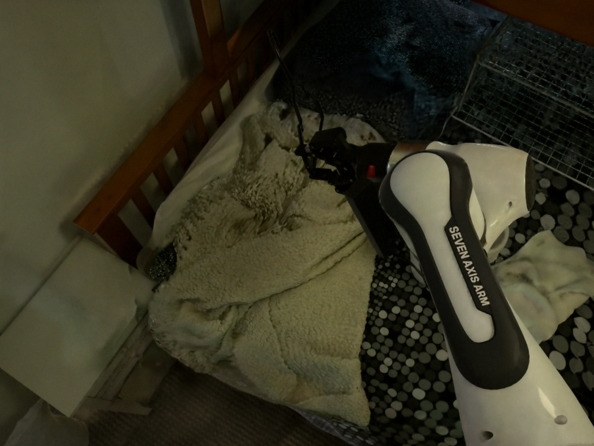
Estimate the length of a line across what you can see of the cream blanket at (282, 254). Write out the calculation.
True span ≈ 55.1 cm
Edges: (180, 216), (370, 287)
Span in pixels = √((370 - 180)² + (287 - 216)²) = 203 px
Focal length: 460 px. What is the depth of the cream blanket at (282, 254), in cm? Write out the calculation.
Depth = focal length × true span / span in pixels = 460 × 55.1 / 203 = 124.9 cm
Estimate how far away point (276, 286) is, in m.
1.180
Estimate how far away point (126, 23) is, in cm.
114.3
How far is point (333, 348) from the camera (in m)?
1.192
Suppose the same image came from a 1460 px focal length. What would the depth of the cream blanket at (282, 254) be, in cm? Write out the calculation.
Depth = focal length × true span / span in pixels = 1460 × 55.1 / 203 = 396.3 cm
